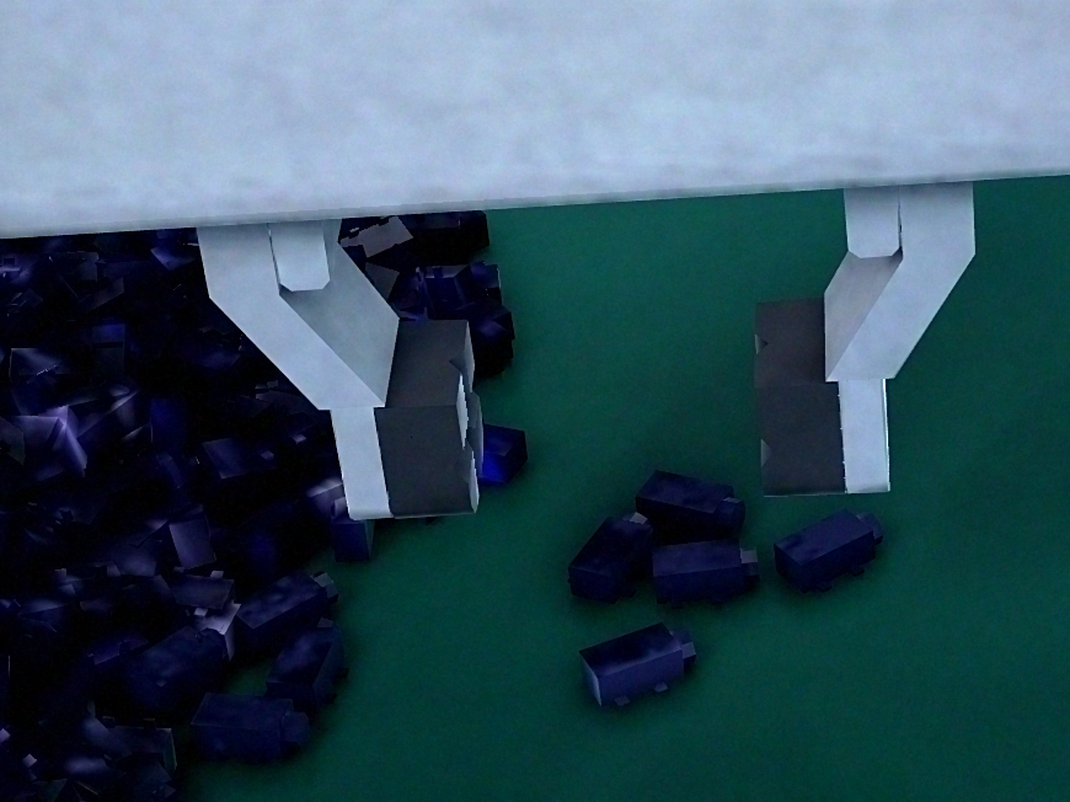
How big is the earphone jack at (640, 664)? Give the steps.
Real span ≈ 1.4 cm
Opposite edges: (586, 684), (693, 646)
Span in pixels = √((693 - 586)² + (684 - 646)²) = 114 px
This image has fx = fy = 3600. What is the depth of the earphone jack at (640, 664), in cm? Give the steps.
Depth = focal length · real span / span in pixels = 3600 · 1.4 / 114 = 44.2 cm
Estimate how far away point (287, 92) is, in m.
0.37
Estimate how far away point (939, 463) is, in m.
0.47
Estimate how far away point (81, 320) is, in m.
0.48
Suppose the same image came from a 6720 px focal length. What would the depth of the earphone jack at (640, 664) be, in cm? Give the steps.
Depth = focal length · real span / span in pixels = 6720 · 1.4 / 114 = 82.5 cm
